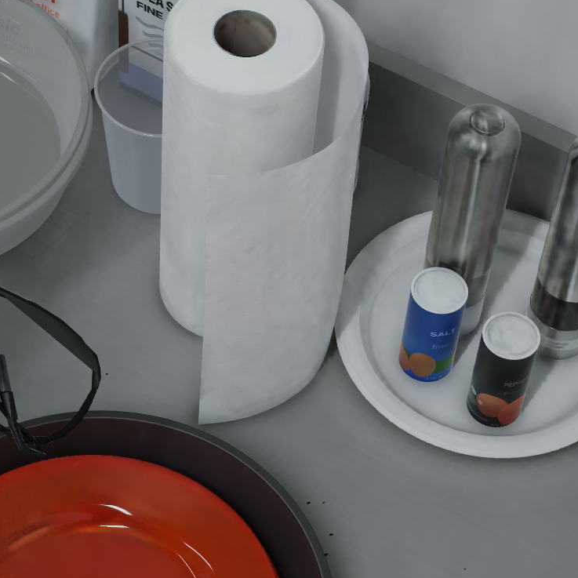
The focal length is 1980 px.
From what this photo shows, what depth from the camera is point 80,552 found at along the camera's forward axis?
1.348 m

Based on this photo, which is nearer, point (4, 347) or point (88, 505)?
point (88, 505)

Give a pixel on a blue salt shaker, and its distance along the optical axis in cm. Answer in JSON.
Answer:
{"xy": [432, 285], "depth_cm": 141.5}

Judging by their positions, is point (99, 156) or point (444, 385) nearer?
point (444, 385)

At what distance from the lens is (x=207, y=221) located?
4.111 feet

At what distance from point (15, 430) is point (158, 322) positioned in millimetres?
369

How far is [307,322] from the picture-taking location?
137.4 cm

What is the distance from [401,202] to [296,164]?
1.167 ft

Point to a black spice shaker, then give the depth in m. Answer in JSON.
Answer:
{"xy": [503, 384], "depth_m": 1.404}

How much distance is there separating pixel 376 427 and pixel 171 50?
1.105ft

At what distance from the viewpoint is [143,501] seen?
1.361m

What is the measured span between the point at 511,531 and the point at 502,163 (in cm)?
26.5

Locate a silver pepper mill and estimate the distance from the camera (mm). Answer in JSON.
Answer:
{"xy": [464, 206], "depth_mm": 1369}

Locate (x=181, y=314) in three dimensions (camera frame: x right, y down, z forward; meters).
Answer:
(-0.080, 0.019, 1.477)

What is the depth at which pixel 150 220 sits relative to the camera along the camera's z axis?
1548 millimetres

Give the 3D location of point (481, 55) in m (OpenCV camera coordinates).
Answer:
(0.145, -0.175, 1.488)

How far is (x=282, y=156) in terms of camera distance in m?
1.322

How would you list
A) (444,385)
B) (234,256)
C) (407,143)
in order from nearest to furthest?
(234,256) → (444,385) → (407,143)

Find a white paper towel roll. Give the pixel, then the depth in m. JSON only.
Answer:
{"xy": [244, 242], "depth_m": 1.273}

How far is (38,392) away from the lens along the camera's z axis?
144.8 centimetres

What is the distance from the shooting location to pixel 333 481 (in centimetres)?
141.8
